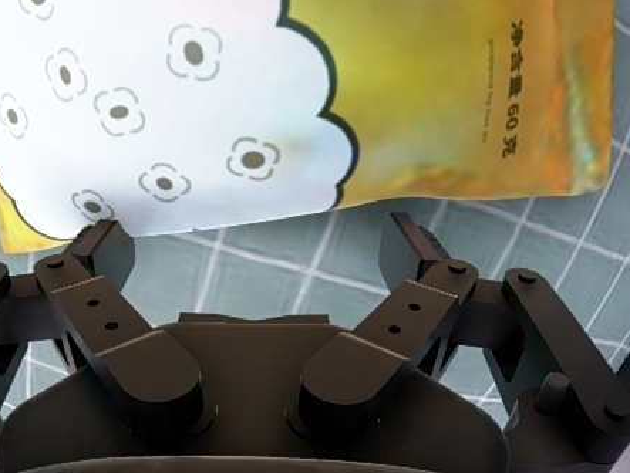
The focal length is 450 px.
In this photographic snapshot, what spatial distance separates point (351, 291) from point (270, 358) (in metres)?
0.108

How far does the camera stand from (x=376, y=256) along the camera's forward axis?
0.177 m

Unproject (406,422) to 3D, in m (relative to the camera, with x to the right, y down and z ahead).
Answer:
(0.015, 0.029, 0.065)

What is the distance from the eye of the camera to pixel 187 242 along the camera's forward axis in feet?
0.551

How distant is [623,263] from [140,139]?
0.743ft

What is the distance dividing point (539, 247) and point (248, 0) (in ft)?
0.529

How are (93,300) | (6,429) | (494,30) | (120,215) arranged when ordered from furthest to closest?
(120,215) → (494,30) → (93,300) → (6,429)

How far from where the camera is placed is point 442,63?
0.100 m

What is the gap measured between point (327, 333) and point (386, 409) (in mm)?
22

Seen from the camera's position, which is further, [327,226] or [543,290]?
[327,226]

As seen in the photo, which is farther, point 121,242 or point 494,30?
point 121,242

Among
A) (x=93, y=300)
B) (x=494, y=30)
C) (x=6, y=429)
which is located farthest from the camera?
(x=494, y=30)

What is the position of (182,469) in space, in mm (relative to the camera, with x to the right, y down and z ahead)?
(-9, 17, 28)

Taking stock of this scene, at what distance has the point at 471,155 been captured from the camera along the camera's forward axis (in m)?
0.126

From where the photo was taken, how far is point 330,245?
0.569 feet

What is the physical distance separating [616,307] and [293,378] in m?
0.215

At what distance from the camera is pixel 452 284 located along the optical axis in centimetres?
10.3

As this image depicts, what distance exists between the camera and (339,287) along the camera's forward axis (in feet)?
0.596

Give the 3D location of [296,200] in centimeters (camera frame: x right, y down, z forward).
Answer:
(-0.5, -1.0, 12.5)

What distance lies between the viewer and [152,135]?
10.2 centimetres

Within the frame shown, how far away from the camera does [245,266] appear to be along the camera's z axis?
17.4 cm

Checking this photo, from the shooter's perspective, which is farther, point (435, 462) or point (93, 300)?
point (93, 300)

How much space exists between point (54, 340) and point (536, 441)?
4.39 inches
